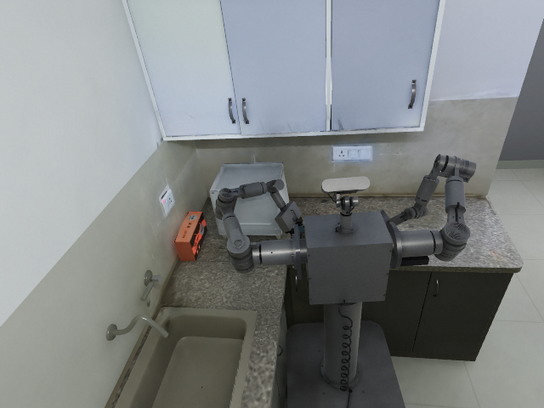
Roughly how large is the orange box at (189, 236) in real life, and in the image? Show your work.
Actual size ≈ 29.7 cm
Edge pixels: (181, 260), (199, 211)
Apparent size = √((199 − 181)² + (260 − 211)²) = 52 px
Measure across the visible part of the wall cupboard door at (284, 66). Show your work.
Actual size ≈ 39.2 cm
Edge pixels: (231, 67), (325, 66)
Apparent size = √((325 − 231)² + (67 − 66)²) = 94 px
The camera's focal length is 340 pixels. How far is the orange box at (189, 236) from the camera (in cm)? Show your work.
Depth = focal length × actual size ÷ apparent size = 340 × 29.7 ÷ 52 = 194.2 cm
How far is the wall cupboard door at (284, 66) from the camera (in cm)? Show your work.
Depth = focal length × actual size ÷ apparent size = 340 × 39.2 ÷ 94 = 141.8 cm
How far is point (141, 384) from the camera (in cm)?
131.9
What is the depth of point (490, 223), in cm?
186.9
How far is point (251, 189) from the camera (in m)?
1.507
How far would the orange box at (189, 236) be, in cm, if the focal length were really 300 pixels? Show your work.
Depth = focal length × actual size ÷ apparent size = 300 × 29.7 ÷ 52 = 171.3 cm
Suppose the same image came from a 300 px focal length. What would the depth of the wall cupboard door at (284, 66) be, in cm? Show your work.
Depth = focal length × actual size ÷ apparent size = 300 × 39.2 ÷ 94 = 125.1 cm
